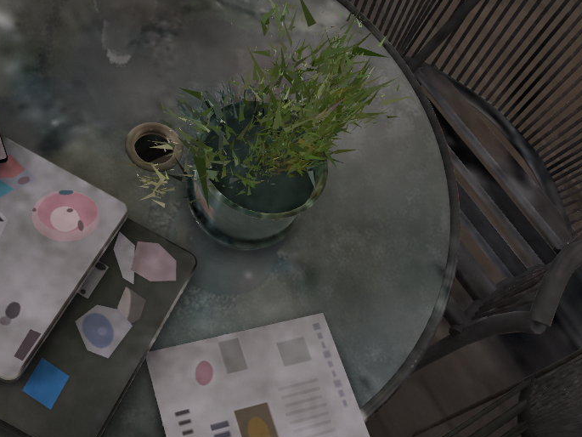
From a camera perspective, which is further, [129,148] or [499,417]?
[499,417]

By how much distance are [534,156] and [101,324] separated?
0.994 meters

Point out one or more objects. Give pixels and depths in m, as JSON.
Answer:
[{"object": "potted plant", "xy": [244, 206], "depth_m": 0.749}, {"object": "white printed paper", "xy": [277, 426], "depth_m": 0.731}]

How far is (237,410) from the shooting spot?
0.727m

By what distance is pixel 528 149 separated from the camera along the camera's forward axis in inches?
56.17

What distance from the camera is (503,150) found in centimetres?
140.7

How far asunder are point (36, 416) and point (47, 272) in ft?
0.445

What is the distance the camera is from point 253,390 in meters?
0.742

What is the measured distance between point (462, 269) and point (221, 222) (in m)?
0.603

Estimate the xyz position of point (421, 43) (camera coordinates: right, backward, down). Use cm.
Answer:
(25.3, -143.9, -33.9)

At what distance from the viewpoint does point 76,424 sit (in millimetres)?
648

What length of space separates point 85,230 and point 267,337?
223 mm

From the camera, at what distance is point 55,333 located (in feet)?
2.237

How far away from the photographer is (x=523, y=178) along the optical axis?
1.386 meters

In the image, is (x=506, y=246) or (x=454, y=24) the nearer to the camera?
(x=506, y=246)

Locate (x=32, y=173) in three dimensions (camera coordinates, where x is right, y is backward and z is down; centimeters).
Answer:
(-26.7, -73.1, -4.7)

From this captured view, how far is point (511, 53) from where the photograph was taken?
1.398m

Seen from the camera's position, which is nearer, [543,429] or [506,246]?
[543,429]
